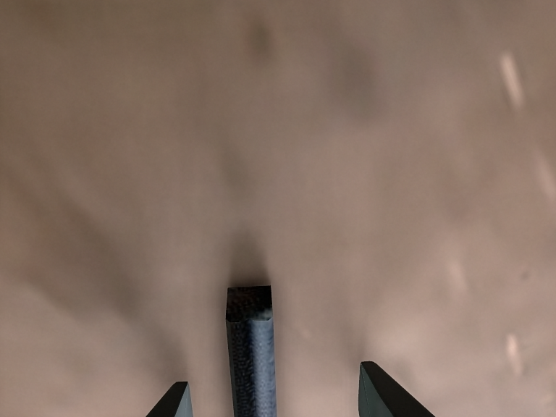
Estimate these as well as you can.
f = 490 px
The surface at (446, 243) and the surface at (439, 30) are 4.3 cm apart.
The distance separating the surface at (132, 319) and the surface at (101, 148) is roughly 3.9 cm.
From the viewpoint of this photo, the surface at (448, 334) is 11.3 cm away.
The surface at (223, 274) and the surface at (101, 415) sit about 5.0 cm from each other.
Measured from the camera, the surface at (439, 30) is 8.5 cm away.
